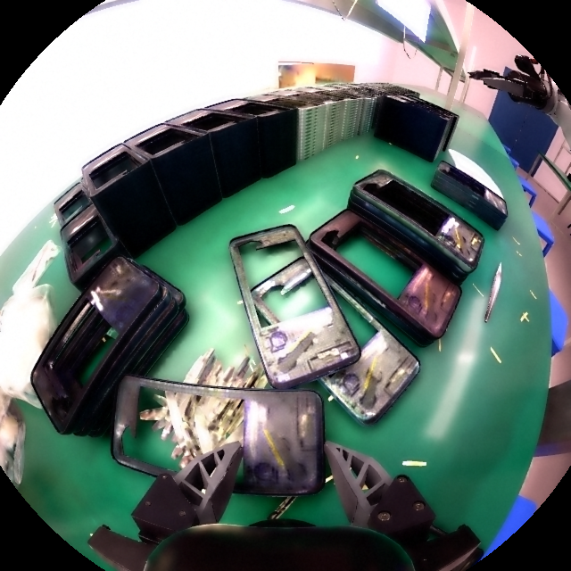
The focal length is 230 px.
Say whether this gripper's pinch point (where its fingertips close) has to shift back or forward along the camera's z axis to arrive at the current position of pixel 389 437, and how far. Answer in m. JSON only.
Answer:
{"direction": "forward", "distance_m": 0.023}

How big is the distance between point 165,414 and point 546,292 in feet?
1.936

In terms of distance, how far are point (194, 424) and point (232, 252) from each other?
0.564ft

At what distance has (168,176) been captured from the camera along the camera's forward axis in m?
0.225

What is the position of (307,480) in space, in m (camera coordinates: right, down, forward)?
(0.015, 0.132, 0.118)

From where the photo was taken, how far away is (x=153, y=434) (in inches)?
6.01

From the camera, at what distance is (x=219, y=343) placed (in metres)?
0.203

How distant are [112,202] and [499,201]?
62.6 centimetres

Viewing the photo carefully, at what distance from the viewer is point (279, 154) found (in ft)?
1.077

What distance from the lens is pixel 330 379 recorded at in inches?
6.99

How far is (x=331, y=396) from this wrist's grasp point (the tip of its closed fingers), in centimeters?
6.2

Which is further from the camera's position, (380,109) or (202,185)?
(380,109)

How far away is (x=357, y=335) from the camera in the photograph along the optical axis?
0.207m

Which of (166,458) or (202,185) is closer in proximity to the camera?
(166,458)

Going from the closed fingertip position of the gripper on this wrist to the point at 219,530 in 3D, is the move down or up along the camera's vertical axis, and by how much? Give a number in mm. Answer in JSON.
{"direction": "up", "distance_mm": 81}

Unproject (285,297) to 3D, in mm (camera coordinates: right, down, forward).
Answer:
(0, 12, 229)

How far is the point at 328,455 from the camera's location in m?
0.117

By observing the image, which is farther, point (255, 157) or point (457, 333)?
point (255, 157)

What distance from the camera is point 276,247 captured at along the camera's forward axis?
0.265m

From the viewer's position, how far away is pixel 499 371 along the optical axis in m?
0.173

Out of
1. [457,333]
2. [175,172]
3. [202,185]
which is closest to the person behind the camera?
[457,333]

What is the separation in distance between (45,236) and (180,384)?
0.506m

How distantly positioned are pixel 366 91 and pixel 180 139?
568mm

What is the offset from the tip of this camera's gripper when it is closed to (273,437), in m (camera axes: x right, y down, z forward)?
(-0.007, -0.007, 0.003)

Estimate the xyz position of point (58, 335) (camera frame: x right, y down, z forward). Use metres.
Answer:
(-0.213, 0.047, 0.140)

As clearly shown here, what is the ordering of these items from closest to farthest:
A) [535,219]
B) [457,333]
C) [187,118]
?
[457,333], [187,118], [535,219]
